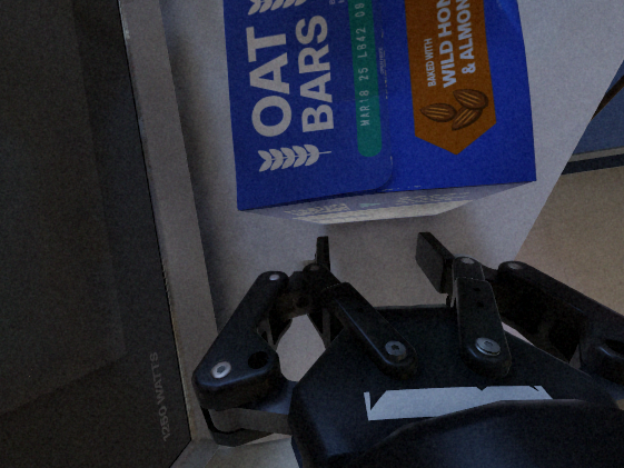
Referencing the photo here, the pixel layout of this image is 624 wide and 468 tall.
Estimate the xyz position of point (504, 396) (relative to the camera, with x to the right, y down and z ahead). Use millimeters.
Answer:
(47, 39, 60)

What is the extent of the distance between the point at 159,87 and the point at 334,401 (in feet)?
0.83

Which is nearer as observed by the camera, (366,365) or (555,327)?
(366,365)

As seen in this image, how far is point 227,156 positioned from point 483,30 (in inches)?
8.60

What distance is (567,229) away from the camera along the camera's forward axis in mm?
764

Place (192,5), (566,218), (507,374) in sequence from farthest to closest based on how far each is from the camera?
(566,218) → (192,5) → (507,374)

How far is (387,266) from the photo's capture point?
0.686ft

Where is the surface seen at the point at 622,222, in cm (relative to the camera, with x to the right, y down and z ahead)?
(94.0, -3.4, 72.8)

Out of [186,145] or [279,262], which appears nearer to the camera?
[279,262]

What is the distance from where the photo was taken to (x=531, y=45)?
0.596ft

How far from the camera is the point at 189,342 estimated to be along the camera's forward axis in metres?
0.19

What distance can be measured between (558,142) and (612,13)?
94mm

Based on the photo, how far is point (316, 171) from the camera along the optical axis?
0.09m

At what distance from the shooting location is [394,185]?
79 millimetres

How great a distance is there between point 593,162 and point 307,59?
919 millimetres

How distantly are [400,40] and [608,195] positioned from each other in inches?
43.16

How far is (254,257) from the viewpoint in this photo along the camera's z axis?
0.790 ft

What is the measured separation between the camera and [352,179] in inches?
3.22

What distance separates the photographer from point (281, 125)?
8.9cm

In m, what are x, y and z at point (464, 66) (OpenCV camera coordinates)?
(0.048, -0.053, 0.077)

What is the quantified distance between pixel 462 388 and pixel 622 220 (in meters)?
1.12

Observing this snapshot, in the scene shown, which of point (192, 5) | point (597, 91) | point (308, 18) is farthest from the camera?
point (192, 5)

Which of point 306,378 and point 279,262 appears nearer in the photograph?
point 306,378
